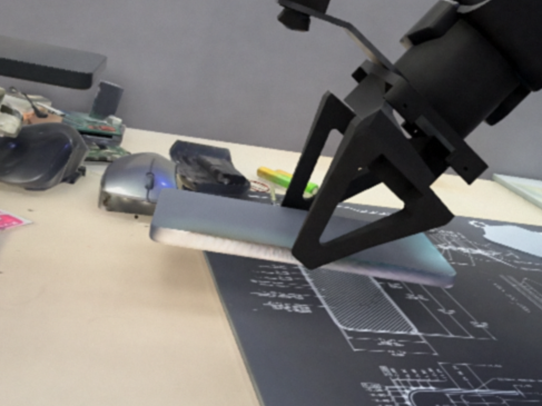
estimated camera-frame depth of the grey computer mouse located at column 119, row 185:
0.473 m
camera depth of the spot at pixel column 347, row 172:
0.348 m
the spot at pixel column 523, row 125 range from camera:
0.810 m
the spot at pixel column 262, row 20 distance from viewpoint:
0.710 m
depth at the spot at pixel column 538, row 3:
0.348 m
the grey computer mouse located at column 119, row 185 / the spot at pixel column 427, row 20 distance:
0.221 m
